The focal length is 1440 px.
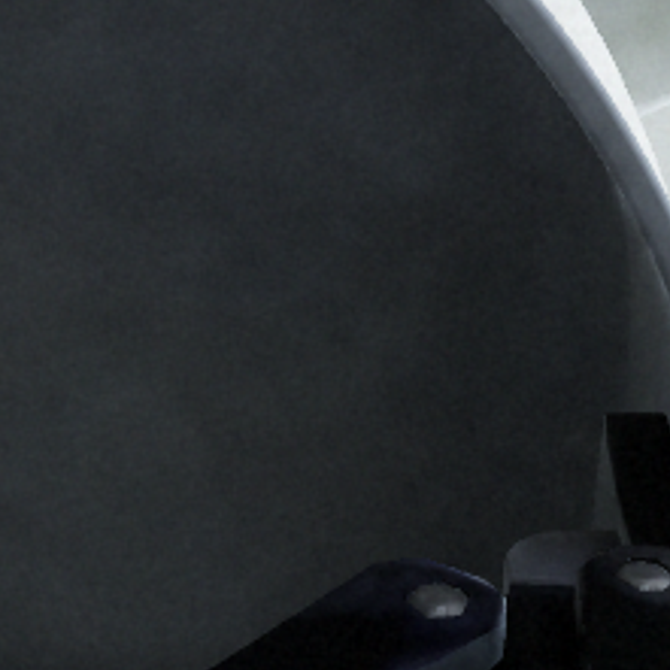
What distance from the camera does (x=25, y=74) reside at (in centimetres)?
23.3

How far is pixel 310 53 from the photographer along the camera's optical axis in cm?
22.6

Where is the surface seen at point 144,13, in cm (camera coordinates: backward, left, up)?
(-22.7, 3.0, 5.1)

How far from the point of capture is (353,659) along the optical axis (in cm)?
11.2

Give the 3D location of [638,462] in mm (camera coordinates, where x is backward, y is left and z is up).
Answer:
(-153, -33, -14)

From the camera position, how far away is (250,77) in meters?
0.229

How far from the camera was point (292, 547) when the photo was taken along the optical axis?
10.23 inches

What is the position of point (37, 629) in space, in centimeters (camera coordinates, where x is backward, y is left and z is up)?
(-27.2, 5.5, -5.4)

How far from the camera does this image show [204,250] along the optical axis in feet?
0.790

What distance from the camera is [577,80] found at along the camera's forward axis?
118mm

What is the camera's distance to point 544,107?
8.60 inches

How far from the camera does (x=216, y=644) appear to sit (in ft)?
0.882
